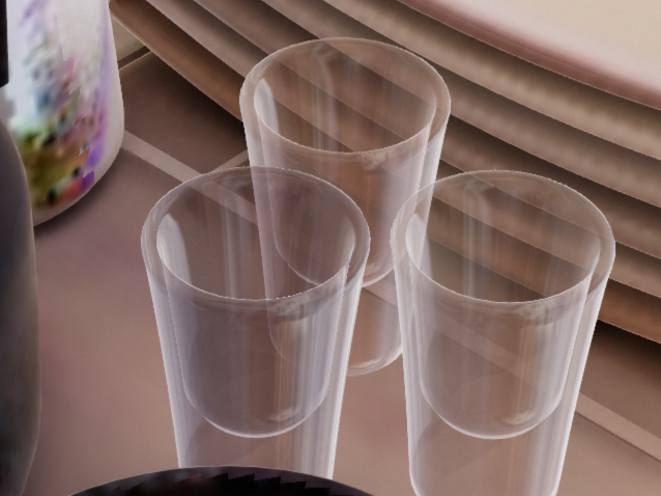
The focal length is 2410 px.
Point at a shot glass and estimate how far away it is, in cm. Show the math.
Pixel: (280, 333)
Endpoints: (154, 311), (354, 327)
Size in the image = sqrt((354 - 154)^2 + (327 - 311)^2) = 201 px
Physical size: about 3.0 cm
Depth = focal length * physical size / size in the image = 2410 * 3.0 / 201 = 36.0 cm
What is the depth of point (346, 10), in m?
0.42
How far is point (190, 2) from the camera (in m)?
0.46
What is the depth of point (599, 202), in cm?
40.9
